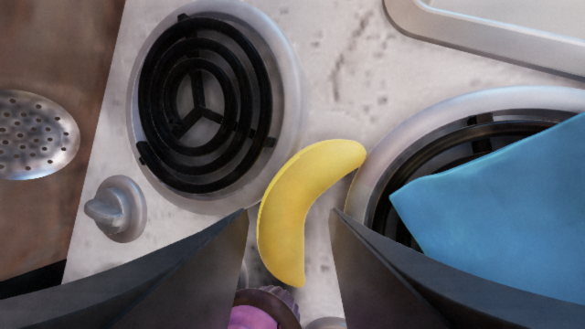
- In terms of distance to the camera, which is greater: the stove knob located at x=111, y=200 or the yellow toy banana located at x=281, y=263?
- the stove knob
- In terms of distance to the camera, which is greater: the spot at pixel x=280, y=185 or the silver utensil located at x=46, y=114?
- the silver utensil located at x=46, y=114
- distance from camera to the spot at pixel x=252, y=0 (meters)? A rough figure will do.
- about 0.14m
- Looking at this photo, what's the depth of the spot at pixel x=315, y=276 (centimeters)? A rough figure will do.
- about 14cm
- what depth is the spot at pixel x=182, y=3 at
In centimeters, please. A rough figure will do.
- about 16cm
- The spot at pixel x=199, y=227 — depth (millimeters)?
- about 161mm
